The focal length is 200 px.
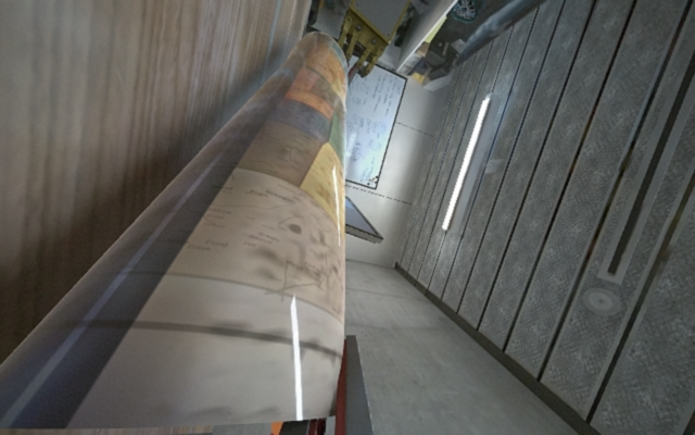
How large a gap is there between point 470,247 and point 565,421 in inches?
41.46

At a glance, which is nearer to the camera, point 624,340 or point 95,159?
point 95,159

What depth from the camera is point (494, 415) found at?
0.931 m

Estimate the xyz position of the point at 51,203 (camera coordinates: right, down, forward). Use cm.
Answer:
(-10.2, -0.5, 7.0)

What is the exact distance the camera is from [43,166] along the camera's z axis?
2.60 inches

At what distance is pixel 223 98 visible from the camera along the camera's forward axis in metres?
0.176

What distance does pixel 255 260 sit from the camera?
0.065 metres

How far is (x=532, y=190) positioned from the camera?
4.557ft

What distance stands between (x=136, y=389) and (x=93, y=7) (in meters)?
0.118

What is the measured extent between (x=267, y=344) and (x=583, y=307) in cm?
163.0

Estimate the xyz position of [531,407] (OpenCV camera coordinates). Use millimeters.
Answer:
(939, 967, 1038)

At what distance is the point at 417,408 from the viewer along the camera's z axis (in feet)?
2.847

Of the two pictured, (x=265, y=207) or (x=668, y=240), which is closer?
(x=265, y=207)

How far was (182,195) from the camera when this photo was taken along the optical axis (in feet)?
0.247

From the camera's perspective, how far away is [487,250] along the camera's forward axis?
159.8 cm

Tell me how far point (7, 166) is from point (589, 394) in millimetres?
1746
